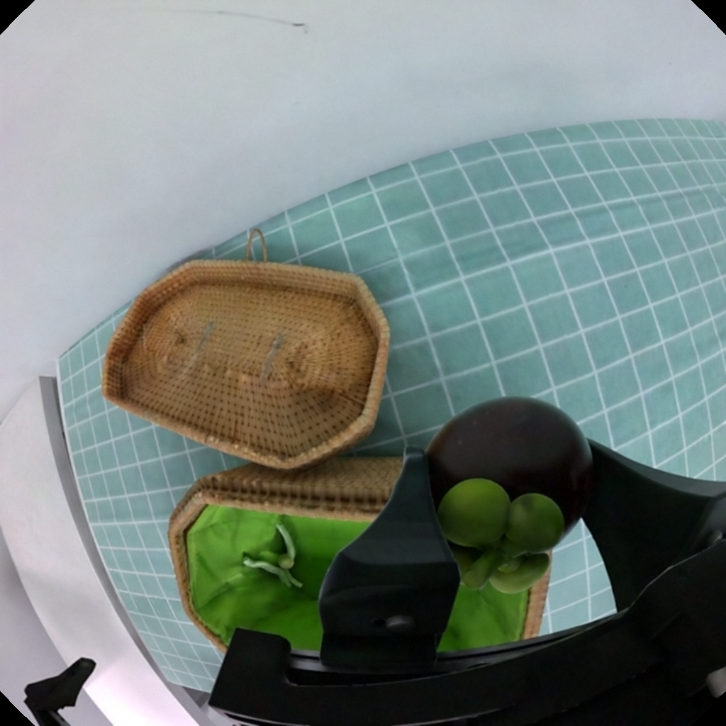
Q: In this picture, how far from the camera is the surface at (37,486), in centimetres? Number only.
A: 40.8
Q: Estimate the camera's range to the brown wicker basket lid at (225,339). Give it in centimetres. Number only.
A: 28.4
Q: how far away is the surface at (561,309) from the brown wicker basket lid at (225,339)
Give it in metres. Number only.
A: 0.305
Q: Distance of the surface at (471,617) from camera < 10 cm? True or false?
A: False.
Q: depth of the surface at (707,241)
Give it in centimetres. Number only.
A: 22.9
